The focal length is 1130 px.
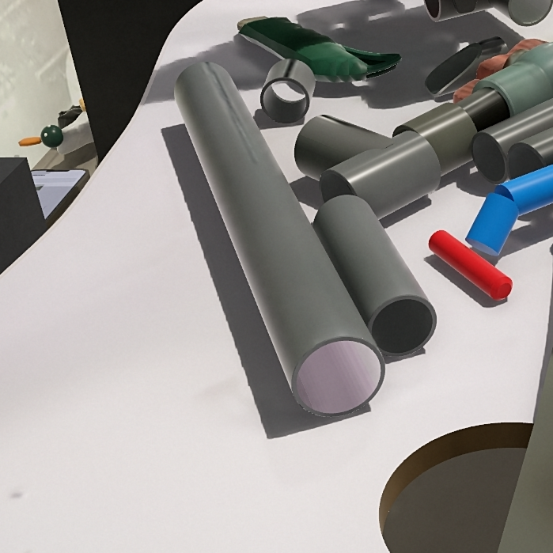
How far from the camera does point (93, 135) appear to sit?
1.044 m

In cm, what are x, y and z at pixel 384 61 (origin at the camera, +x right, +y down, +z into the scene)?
(6.5, -12.9, 67.9)

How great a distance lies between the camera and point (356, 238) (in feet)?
1.552

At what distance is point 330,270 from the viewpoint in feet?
1.476

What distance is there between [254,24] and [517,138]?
0.273m

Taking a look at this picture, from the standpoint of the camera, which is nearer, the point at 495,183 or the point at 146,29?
the point at 495,183

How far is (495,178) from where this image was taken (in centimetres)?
55.4

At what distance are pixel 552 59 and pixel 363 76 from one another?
12.6cm

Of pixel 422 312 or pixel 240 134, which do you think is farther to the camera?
pixel 240 134

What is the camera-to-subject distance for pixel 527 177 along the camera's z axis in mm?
491

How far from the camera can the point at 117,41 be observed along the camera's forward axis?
3.225ft

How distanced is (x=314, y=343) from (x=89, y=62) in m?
0.662

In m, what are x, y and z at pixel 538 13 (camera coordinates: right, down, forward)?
(0.160, -0.160, 0.690)

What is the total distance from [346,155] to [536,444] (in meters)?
0.201

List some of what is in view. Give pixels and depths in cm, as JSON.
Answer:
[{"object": "grey pipe tee", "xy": [410, 161], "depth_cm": 52.9}, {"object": "small grey pipe ring", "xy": [269, 104], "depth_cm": 65.7}, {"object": "green utility knife", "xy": [331, 55], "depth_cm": 67.7}, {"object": "long grey pipe", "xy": [349, 355], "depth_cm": 44.2}]

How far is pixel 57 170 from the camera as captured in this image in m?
1.300

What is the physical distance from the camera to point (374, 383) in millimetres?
419

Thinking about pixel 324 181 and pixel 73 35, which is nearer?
pixel 324 181
